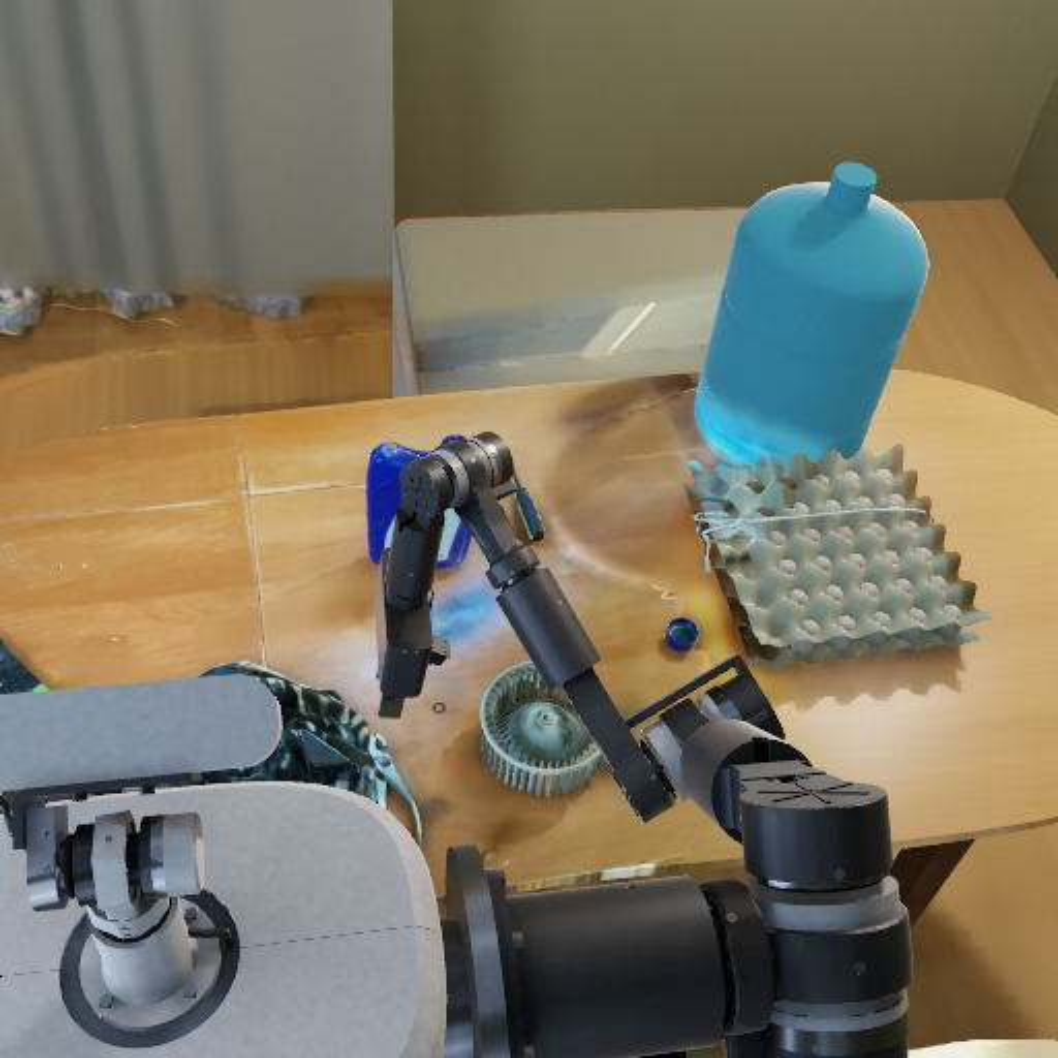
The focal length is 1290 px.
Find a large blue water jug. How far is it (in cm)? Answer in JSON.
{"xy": [821, 362], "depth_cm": 165.8}
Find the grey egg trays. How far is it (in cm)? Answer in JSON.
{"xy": [850, 563], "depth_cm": 164.1}
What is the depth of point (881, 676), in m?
1.629
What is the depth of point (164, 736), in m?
0.586
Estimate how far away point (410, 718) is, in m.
1.533
